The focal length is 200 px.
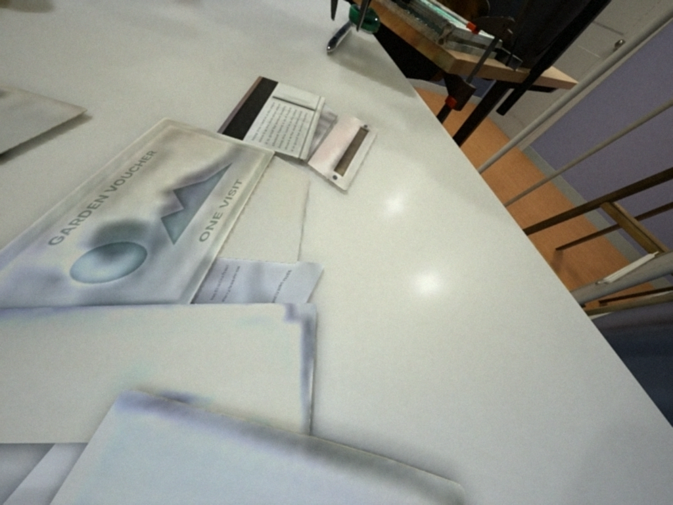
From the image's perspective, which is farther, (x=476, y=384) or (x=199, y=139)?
(x=199, y=139)

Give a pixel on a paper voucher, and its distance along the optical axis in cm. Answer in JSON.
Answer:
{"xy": [191, 187], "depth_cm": 8.3}

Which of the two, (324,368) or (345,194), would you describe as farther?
(345,194)

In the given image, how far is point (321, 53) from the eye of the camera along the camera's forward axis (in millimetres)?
212

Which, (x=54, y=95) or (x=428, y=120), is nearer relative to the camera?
(x=54, y=95)

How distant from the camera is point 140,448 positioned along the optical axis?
43mm

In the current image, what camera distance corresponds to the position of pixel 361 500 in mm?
48

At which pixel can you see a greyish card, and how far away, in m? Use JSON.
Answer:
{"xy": [328, 118], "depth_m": 0.143}

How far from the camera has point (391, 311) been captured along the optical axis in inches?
3.28

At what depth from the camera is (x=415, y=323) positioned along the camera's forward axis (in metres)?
0.08

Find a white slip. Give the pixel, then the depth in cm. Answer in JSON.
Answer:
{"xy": [259, 219], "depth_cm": 8.5}

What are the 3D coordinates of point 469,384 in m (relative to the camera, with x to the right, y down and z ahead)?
(0.052, 0.052, 0.077)

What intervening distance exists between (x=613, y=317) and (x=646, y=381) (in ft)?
3.72

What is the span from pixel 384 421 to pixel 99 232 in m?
0.11

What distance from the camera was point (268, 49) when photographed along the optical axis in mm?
181

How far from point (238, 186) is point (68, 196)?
0.06m

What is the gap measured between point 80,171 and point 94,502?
10.4 cm

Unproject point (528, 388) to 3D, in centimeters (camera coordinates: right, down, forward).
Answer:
(8.1, 5.8, 8.3)

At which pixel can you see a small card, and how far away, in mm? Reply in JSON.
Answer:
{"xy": [344, 143], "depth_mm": 133}

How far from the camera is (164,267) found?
0.07 metres

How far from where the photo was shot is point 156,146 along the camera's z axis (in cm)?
9.0
